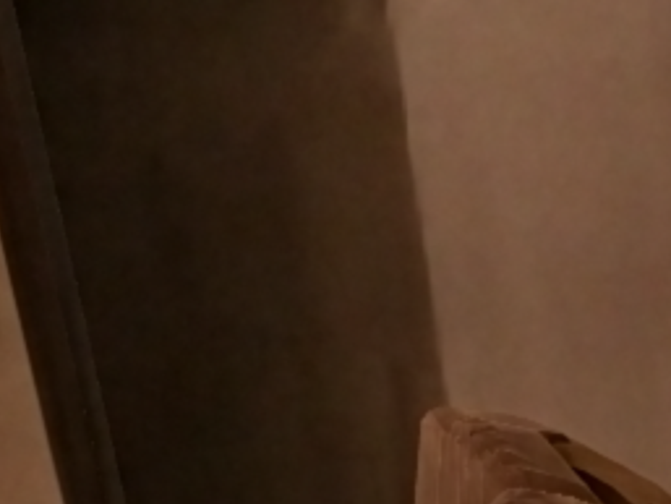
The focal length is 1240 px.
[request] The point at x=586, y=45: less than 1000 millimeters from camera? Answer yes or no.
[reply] yes
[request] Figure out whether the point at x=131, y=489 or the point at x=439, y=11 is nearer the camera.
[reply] the point at x=439, y=11
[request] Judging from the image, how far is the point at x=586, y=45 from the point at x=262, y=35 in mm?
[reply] 136 millimeters
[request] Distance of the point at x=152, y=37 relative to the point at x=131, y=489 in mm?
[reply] 243 millimeters
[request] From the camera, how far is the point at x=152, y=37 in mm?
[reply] 554 millimeters
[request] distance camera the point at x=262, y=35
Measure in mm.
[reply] 538 millimeters
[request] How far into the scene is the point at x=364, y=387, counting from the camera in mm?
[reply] 585 millimeters
